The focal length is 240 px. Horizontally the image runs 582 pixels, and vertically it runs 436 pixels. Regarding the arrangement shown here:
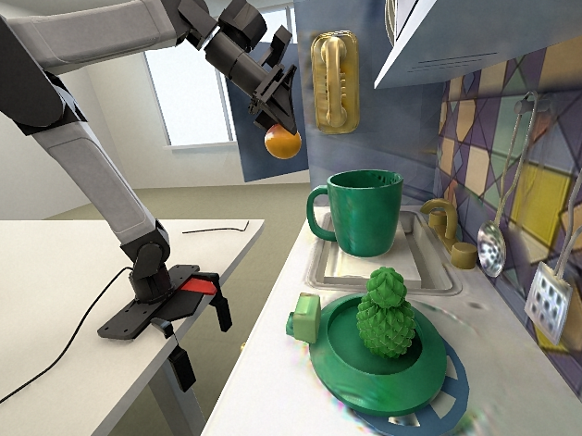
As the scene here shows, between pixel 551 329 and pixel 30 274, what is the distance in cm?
103.1

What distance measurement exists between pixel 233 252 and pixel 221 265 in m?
0.061

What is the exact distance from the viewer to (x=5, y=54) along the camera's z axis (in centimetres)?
31.8

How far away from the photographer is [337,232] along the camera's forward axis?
32.4 cm

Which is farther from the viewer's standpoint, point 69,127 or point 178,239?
point 178,239

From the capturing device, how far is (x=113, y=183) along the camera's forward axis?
0.423 m

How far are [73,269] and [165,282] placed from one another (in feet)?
1.264

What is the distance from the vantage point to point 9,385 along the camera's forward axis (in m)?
0.410

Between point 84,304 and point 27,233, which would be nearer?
point 84,304

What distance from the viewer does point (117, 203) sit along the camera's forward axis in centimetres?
43.4

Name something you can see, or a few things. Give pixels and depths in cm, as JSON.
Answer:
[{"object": "green pineapple", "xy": [381, 316], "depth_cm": 16.1}, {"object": "gold telephone handset", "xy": [334, 53], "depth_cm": 33.9}, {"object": "silver slotted spatula", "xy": [550, 319], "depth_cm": 14.0}, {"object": "green mug", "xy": [377, 202], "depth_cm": 27.0}, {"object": "silver skimmer", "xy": [489, 230], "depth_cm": 20.8}]

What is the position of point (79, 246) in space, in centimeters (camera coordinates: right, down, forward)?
(-67.0, 9.0, 85.8)

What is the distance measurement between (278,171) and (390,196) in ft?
1.363

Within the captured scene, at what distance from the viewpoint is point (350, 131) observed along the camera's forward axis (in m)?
0.413

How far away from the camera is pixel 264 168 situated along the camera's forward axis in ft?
2.061

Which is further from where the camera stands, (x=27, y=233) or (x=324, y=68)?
(x=27, y=233)

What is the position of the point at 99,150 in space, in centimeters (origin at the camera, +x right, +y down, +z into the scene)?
(-29.6, -10.8, 41.0)

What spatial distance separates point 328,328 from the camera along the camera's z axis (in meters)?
0.206
